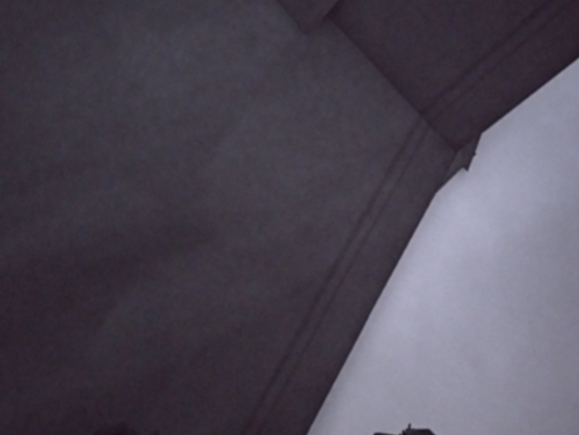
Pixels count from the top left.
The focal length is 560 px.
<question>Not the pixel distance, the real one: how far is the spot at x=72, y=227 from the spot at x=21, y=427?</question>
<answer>Just about 4.8 cm.</answer>
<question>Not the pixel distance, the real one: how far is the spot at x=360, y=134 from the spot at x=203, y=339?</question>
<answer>Just about 7.4 cm.</answer>
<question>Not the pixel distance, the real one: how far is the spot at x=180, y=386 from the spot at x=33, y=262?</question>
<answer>Just about 4.8 cm.</answer>
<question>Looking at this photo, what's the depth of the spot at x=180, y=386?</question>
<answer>I'd estimate 14.5 cm.</answer>
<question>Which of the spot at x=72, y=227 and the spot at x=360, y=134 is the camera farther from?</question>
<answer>The farther one is the spot at x=360, y=134.</answer>
